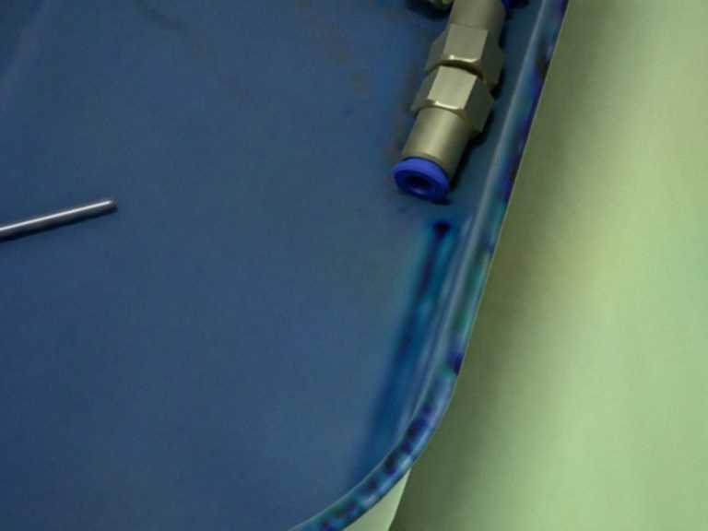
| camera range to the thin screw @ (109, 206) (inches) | 16.4 |
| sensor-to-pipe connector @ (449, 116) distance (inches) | 16.3 |
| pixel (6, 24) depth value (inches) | 17.6 |
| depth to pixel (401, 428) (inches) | 15.1 |
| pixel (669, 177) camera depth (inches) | 16.6 |
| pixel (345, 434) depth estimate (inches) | 15.3 |
